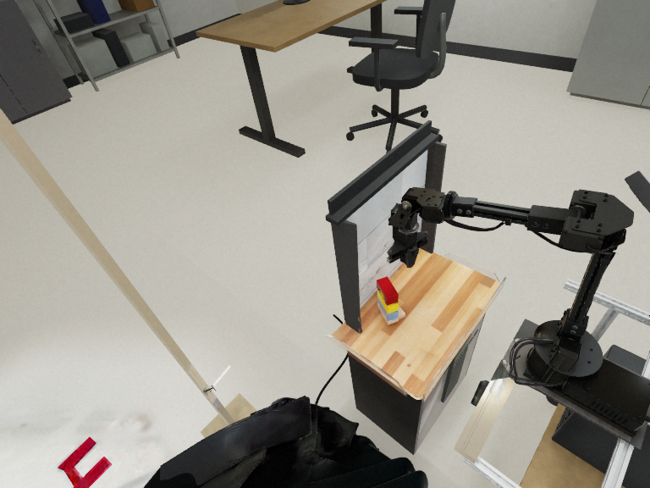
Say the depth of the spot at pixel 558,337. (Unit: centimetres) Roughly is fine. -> 72
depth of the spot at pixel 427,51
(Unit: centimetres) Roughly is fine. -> 207
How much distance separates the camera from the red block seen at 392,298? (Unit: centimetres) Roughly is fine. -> 87
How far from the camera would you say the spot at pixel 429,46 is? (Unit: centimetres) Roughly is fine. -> 205
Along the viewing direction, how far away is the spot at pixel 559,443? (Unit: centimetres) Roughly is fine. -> 103
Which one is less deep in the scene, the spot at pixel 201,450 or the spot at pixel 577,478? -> spot at pixel 201,450
